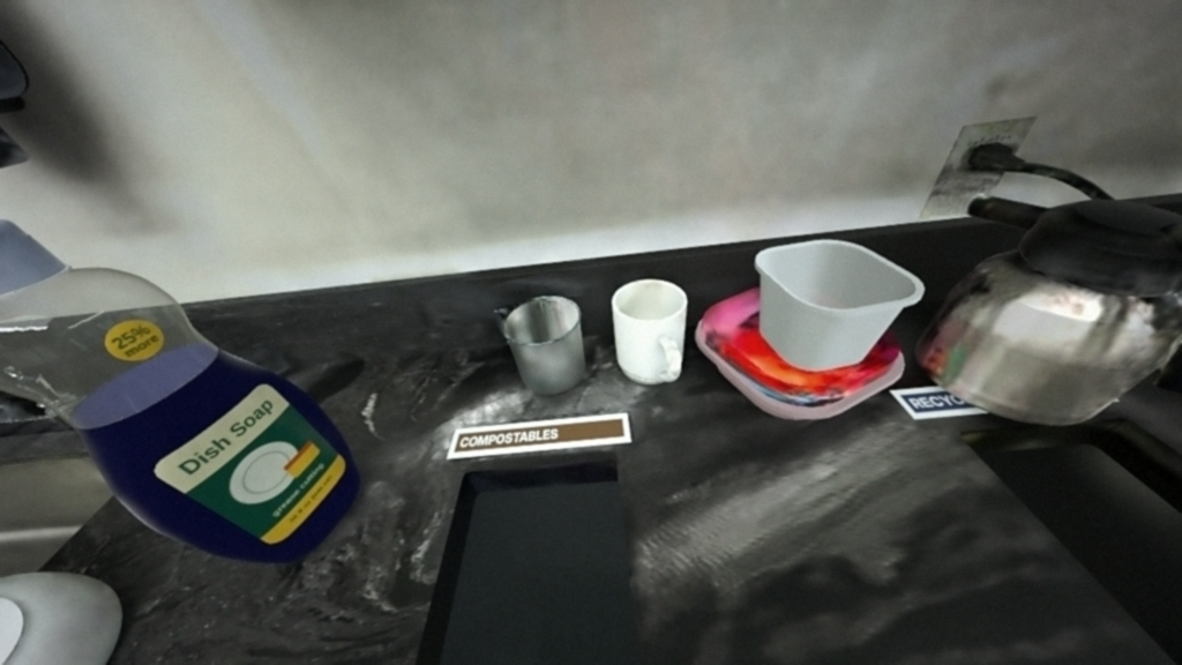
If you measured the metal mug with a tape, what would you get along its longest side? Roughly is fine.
~11 centimetres

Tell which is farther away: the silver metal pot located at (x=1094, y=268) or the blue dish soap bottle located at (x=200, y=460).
the silver metal pot

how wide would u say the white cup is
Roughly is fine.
~7 centimetres

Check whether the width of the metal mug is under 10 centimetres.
yep

